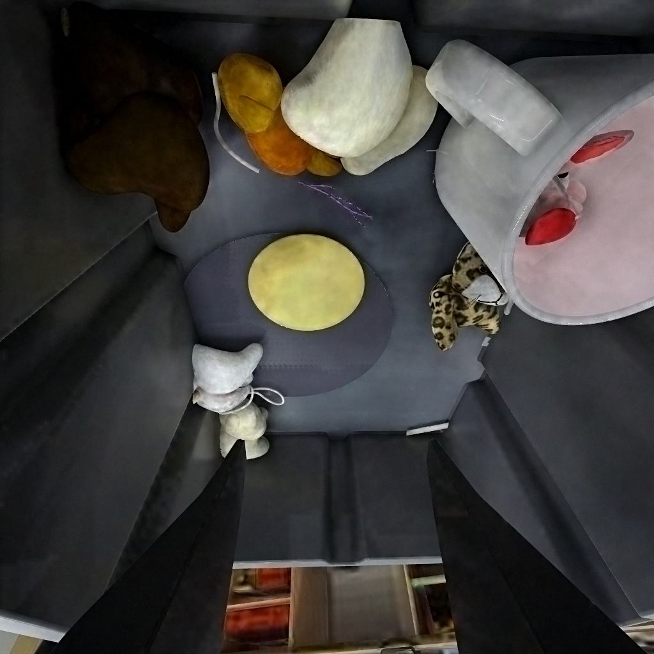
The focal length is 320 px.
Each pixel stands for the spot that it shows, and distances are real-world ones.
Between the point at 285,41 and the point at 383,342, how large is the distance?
0.18 metres

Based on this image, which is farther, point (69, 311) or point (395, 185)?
point (395, 185)

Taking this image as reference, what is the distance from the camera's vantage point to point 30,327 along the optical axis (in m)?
0.11

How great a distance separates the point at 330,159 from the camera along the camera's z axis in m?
0.15

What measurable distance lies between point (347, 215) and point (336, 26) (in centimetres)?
8.2

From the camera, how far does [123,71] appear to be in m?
0.10

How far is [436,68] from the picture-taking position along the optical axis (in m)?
0.09

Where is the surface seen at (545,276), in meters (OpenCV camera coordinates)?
(0.094, -0.022, 0.139)

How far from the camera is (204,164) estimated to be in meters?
0.11

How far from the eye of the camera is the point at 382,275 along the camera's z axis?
205 millimetres

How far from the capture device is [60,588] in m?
0.12

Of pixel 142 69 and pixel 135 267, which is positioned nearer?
pixel 142 69

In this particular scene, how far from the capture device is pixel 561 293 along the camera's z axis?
130 mm

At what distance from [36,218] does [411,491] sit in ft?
1.02

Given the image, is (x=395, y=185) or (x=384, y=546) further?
(x=384, y=546)

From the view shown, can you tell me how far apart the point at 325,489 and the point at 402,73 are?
29.5 centimetres

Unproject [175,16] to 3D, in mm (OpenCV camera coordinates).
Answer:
(-59, -120, 124)

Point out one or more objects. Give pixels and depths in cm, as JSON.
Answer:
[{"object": "white plush toy", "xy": [347, 80], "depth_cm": 10.6}, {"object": "yellow orange plush toy", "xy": [241, 92], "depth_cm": 10.7}, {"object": "white plush bird", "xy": [220, 382], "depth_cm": 22.0}, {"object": "dark brown plush toy", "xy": [110, 159], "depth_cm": 10.5}]
